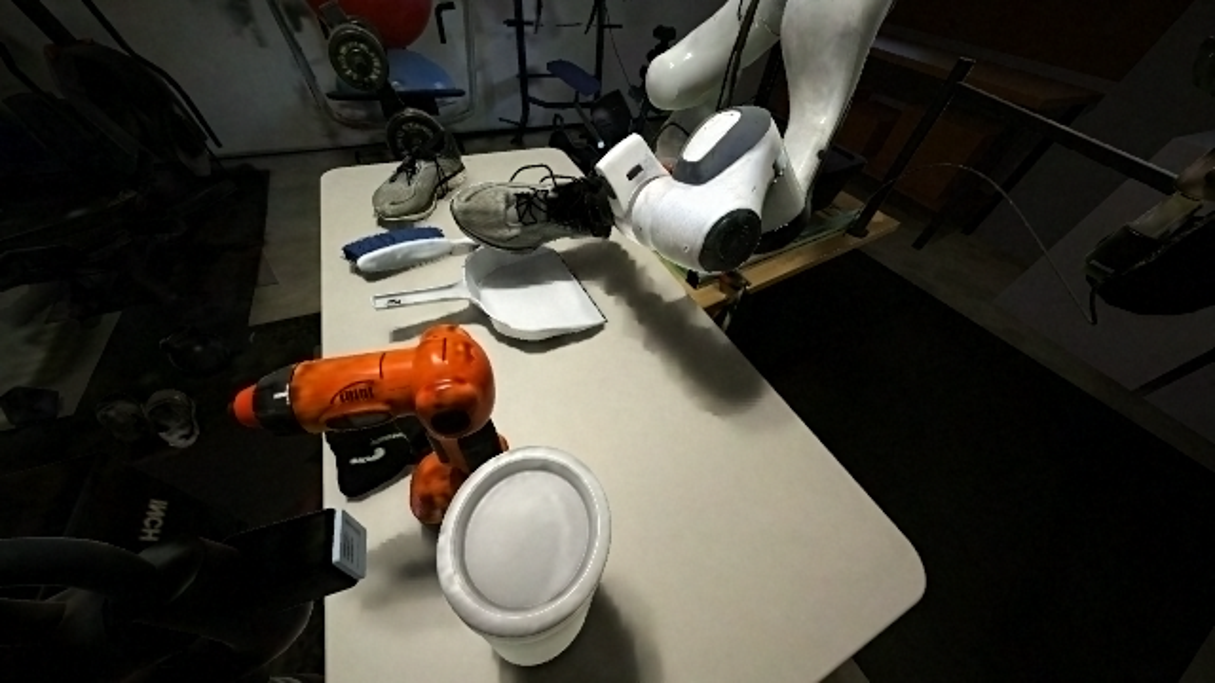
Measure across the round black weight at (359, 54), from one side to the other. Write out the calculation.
Physical span ≈ 12.8 cm
Edges: (339, 75), (375, 40)
Apparent span = √((375 − 339)² + (75 − 40)²) = 50 px
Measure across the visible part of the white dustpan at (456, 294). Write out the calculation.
Physical span ≈ 33.3 cm
Edges: (372, 297), (586, 290)
Apparent span = √((586 − 372)² + (297 − 290)²) = 214 px
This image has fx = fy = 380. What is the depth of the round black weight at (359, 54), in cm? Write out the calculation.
Depth = focal length × physical span ÷ apparent span = 380 × 12.8 ÷ 50 = 97.3 cm
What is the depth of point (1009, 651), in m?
1.12
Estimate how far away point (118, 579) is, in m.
0.10
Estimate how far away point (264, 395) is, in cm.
24.4
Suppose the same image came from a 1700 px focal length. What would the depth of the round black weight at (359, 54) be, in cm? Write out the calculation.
Depth = focal length × physical span ÷ apparent span = 1700 × 12.8 ÷ 50 = 435.2 cm
